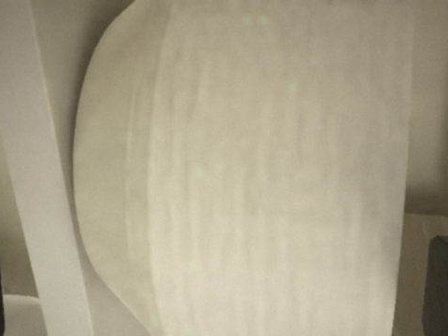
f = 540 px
Are the gripper and the point at (339, 7) aligned to within 0.03 m?
Options: Yes | No
Answer: No
Are the gripper and the point at (162, 175) aligned to within 0.01 m?
Options: Yes | No
Answer: No
I need to line up with the point at (441, 109). How far sideways?
Options: left by 0.18 m | right by 0.18 m
Answer: right by 0.18 m
How far forward along the tool axis does the point at (441, 109) sit relative to the gripper's fingertips?
Options: 0.52 m | 0.30 m
Answer: 0.30 m
